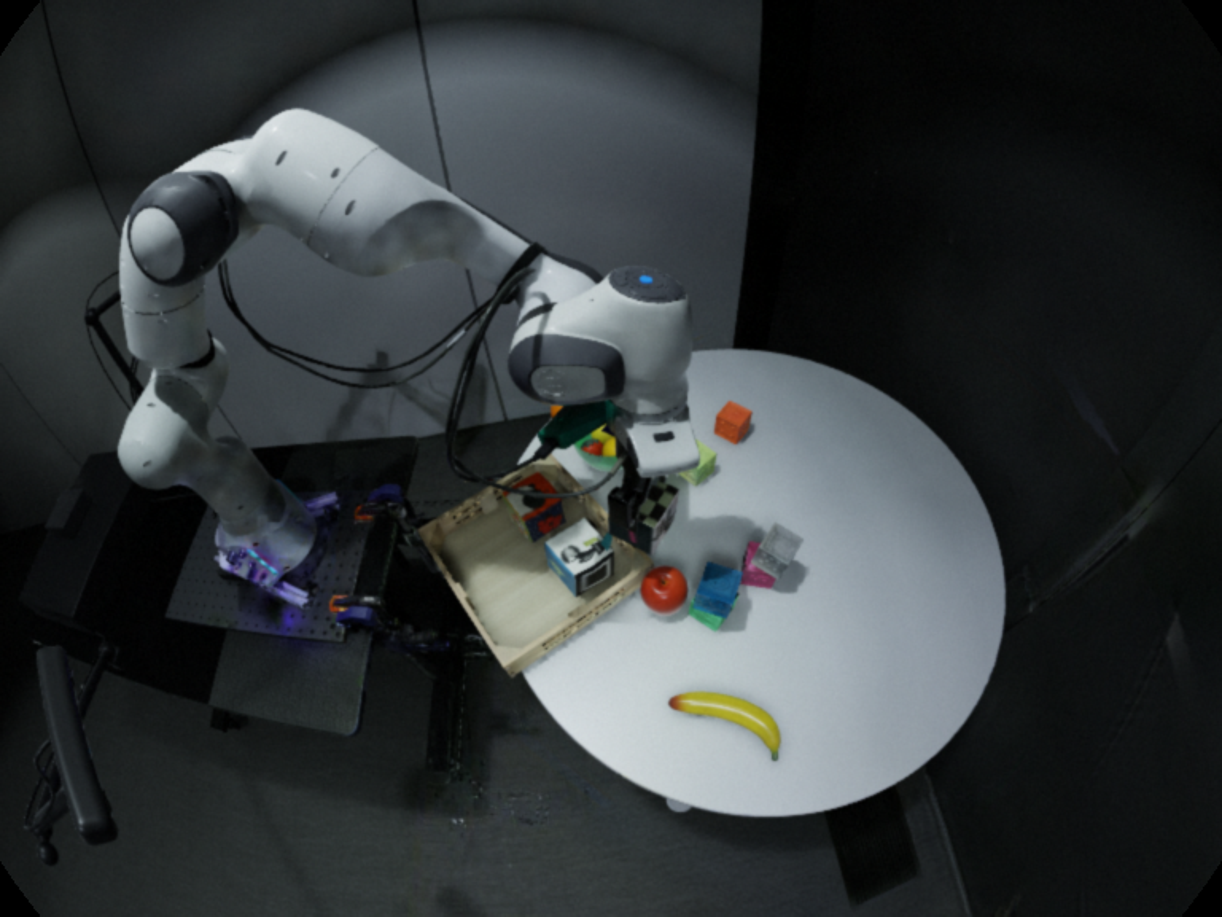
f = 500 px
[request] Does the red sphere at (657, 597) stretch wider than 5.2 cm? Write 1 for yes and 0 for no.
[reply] 1
